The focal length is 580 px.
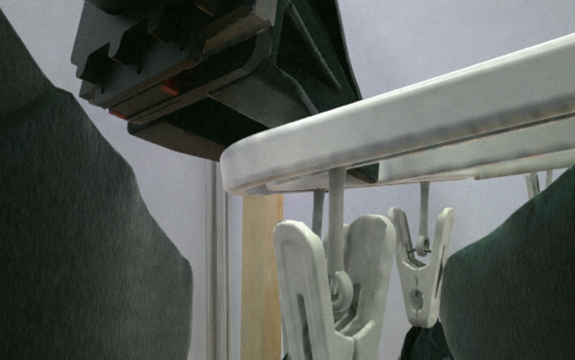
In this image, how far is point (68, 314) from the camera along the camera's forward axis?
0.046 metres

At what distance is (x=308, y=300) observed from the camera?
5.24 inches

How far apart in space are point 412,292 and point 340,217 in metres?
0.143

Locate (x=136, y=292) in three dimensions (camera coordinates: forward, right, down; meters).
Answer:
(0.066, -0.017, 0.013)

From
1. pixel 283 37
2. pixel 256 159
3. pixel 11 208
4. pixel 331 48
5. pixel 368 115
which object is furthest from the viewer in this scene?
pixel 331 48

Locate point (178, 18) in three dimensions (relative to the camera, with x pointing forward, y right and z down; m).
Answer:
(0.155, -0.029, -0.043)

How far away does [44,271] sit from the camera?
0.137 ft

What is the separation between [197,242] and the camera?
2.799ft

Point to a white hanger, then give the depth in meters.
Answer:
[512, 118], 0.104 meters

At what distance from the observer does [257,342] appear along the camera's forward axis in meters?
0.283

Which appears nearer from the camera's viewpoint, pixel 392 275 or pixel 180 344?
pixel 180 344

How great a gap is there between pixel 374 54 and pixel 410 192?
0.629 ft

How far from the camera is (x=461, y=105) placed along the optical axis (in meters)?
0.109

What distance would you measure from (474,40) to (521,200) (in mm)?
210

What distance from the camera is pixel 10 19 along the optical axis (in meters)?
0.550

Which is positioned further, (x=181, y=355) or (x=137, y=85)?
(x=137, y=85)

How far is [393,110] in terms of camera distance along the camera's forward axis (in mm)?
119
